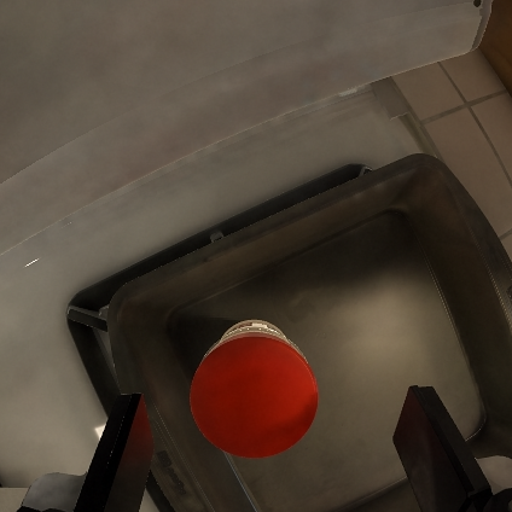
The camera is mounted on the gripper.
The three-part move needed to put the fingertips on the spot at (x=459, y=248) is 5 inches to the right, 0 inches up and 5 inches forward.
The spot at (x=476, y=266) lies roughly 7 inches from the fingertips.
